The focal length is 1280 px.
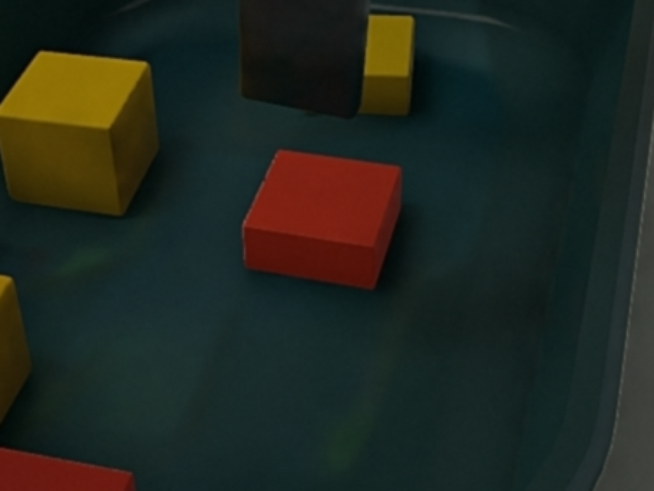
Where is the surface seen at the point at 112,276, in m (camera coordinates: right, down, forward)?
(-0.048, 0.007, 0.287)

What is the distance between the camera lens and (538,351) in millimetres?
256

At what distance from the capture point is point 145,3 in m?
0.368

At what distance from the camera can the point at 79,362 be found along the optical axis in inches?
10.49

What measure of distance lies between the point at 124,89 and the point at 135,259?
1.58 inches

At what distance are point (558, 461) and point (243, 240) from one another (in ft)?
0.425

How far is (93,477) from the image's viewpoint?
8.90 inches

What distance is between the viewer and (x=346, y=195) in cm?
28.7

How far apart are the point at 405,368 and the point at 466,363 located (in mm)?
12

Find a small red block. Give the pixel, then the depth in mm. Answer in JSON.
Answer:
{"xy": [344, 228], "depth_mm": 279}

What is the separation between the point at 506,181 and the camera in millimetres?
311

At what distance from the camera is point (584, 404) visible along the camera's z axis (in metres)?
0.188

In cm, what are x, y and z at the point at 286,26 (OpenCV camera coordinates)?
(-0.7, -3.7, 21.5)

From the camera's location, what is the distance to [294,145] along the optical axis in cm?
32.4

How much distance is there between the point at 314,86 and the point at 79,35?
0.149 m
